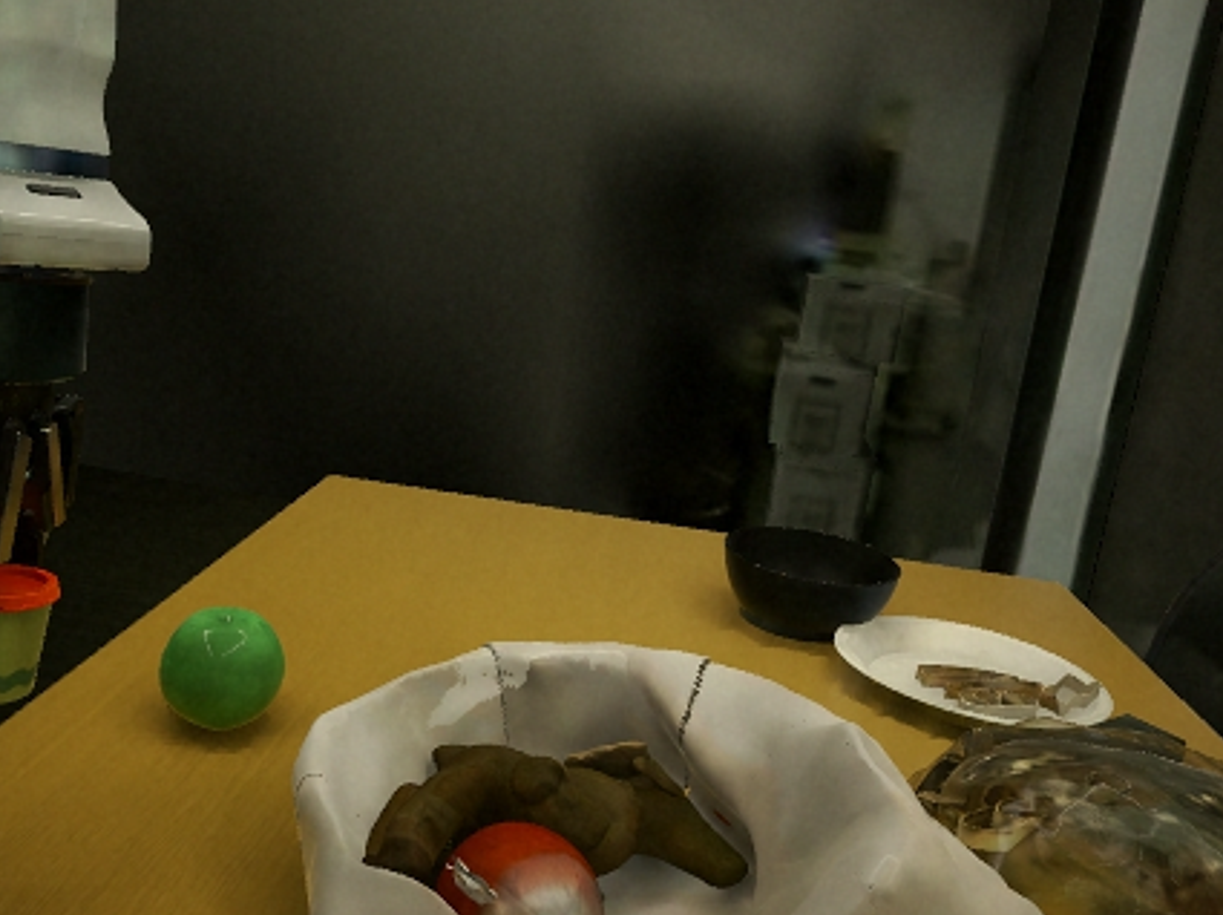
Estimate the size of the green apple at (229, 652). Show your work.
Actual size ≈ 8.1 cm
Opposite edges: (195, 722), (251, 610)
Size in the image = √((251 - 195)² + (722 - 610)²) = 125 px
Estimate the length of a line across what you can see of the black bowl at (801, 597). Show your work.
Actual size ≈ 14.9 cm
Opposite edges: (728, 572), (888, 599)
Size in the image = √((888 - 728)² + (599 - 572)²) = 162 px
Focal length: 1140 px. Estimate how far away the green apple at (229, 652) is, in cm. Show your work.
Depth = focal length · actual size / size in the image = 1140 · 8.1 / 125 = 73.9 cm
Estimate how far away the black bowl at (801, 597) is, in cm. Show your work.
Depth = focal length · actual size / size in the image = 1140 · 14.9 / 162 = 104.9 cm
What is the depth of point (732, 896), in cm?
65.2
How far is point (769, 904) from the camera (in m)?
0.507
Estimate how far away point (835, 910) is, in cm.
41.9
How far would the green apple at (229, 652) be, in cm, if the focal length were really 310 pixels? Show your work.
Depth = focal length · actual size / size in the image = 310 · 8.1 / 125 = 20.1 cm
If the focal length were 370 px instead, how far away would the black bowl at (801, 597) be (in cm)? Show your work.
Depth = focal length · actual size / size in the image = 370 · 14.9 / 162 = 34.0 cm
